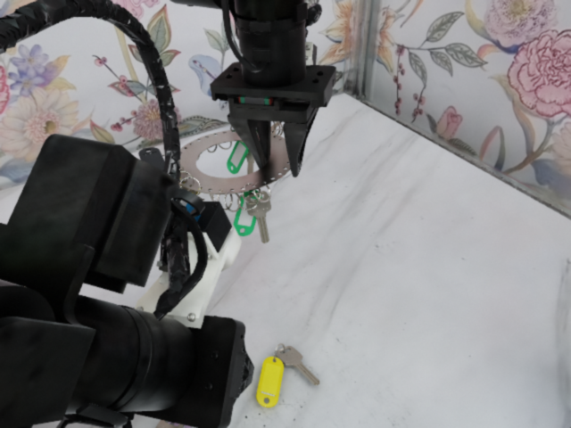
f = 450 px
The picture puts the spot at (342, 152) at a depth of 31.0 inches.
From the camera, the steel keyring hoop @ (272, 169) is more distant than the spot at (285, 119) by 2.3 inches.
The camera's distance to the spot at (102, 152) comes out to 7.9 inches.
